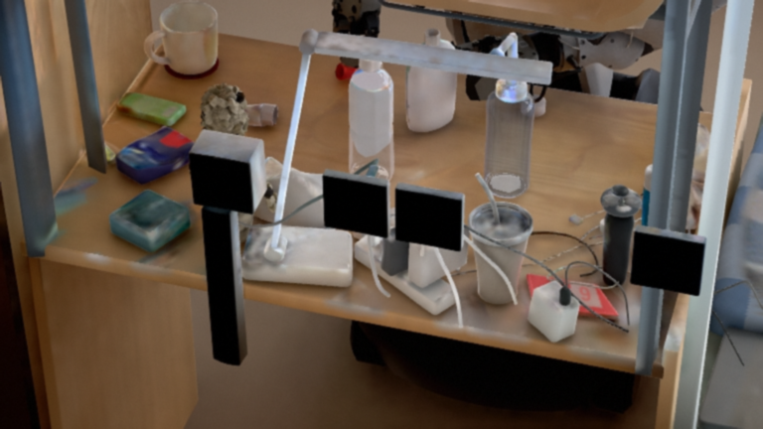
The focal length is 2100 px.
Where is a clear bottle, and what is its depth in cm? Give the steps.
Position in the image: (505, 168)
Endpoints: (484, 143), (531, 146)
Span in pixels = sqrt((531 - 484)^2 + (146 - 143)^2) = 47 px
True span ≈ 6.5 cm
Distance from the camera = focal length * true span / span in pixels = 2100 * 6.5 / 47 = 290.4 cm
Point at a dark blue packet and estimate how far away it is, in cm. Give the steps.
Position in the image: (147, 155)
Endpoints: (121, 172), (188, 138)
Span in pixels = sqrt((188 - 121)^2 + (172 - 138)^2) = 75 px
True span ≈ 10.9 cm
Distance from the camera = focal length * true span / span in pixels = 2100 * 10.9 / 75 = 305.2 cm
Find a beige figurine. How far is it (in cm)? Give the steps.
Position in the image: (230, 105)
Endpoints: (200, 104), (245, 111)
Span in pixels = sqrt((245 - 200)^2 + (111 - 104)^2) = 46 px
True span ≈ 6.0 cm
Distance from the camera = focal length * true span / span in pixels = 2100 * 6.0 / 46 = 273.9 cm
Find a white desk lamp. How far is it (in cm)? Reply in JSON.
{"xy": [501, 64], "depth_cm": 255.5}
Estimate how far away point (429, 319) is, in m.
2.74
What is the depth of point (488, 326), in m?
2.73
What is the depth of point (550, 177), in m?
2.98
